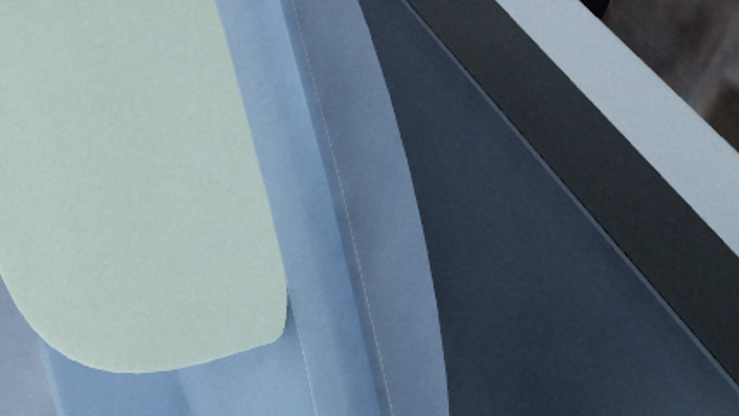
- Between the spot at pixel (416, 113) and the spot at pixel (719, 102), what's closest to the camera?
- the spot at pixel (416, 113)
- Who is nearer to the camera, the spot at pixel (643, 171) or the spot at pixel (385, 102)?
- the spot at pixel (385, 102)
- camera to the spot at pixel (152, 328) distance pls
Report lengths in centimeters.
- 14.7 centimetres
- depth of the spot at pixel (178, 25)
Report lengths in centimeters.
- 13.7 centimetres
